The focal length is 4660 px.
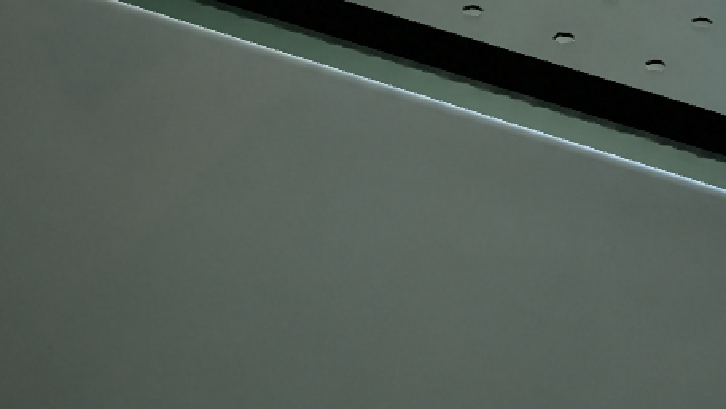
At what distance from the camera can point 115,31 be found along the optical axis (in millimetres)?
945

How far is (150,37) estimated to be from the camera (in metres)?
0.94

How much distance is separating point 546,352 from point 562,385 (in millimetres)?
11

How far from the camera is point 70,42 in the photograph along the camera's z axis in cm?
94.0

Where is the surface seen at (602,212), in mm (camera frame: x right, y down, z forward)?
(46, 2, 891)

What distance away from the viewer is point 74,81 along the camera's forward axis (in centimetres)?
92.6

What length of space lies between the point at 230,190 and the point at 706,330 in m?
0.10

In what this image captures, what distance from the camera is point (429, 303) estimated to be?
860 millimetres

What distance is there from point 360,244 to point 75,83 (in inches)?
3.18

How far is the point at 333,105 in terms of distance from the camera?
0.92 m

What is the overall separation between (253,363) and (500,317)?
4.9 cm

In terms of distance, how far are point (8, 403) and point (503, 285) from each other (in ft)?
0.33

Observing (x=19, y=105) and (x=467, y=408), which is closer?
(x=467, y=408)

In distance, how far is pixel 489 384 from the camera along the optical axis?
838mm

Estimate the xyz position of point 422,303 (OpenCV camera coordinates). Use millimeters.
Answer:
(11, 18, 860)

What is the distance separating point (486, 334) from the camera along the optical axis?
2.795 feet

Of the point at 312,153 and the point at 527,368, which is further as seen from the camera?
the point at 312,153

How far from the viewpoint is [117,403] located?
0.83 metres

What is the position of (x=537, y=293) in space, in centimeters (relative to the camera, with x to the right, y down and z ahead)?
(3.2, 1.7, 86.5)

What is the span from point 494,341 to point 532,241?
3.7cm

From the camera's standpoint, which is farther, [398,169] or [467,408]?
[398,169]
